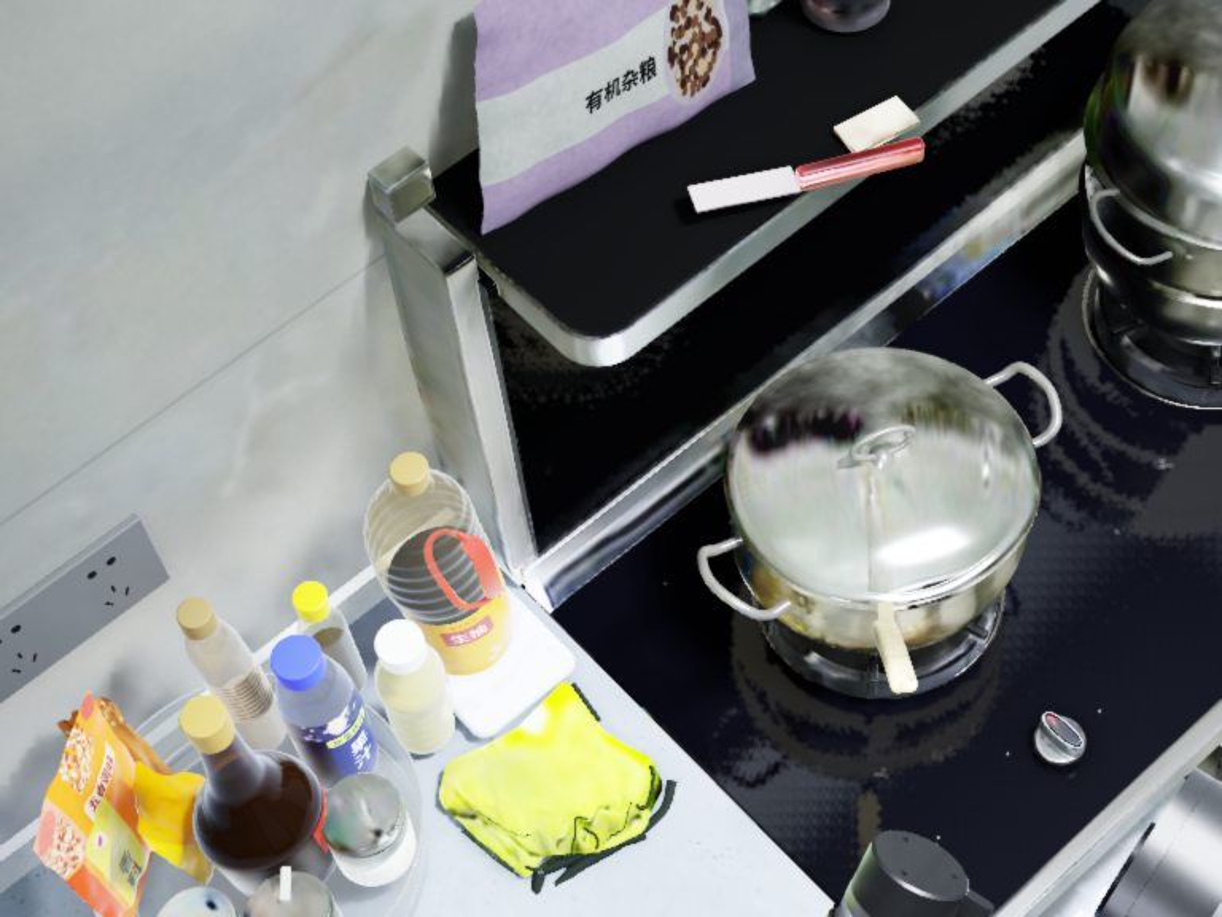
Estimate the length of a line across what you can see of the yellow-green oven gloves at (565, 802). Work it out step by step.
Actual span ≈ 13.9 cm
Opposite edges: (498, 738), (615, 851)
Apparent span = √((615 - 498)² + (851 - 738)²) = 163 px
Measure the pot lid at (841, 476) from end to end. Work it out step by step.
Actual span ≈ 25.3 cm
Opposite edges: (725, 476), (1039, 476)
Apparent span = 1039 - 725 = 314 px
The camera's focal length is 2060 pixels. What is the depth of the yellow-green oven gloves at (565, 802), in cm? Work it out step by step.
Depth = focal length · actual span / apparent span = 2060 · 13.9 / 163 = 175.7 cm
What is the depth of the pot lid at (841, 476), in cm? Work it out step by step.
Depth = focal length · actual span / apparent span = 2060 · 25.3 / 314 = 166.0 cm
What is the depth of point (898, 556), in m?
1.619
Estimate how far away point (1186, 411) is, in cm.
189.0
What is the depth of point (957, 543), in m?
1.625
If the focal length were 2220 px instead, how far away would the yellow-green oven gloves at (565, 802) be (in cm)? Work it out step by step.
Depth = focal length · actual span / apparent span = 2220 · 13.9 / 163 = 189.3 cm
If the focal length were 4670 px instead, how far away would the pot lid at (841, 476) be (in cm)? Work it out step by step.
Depth = focal length · actual span / apparent span = 4670 · 25.3 / 314 = 376.3 cm
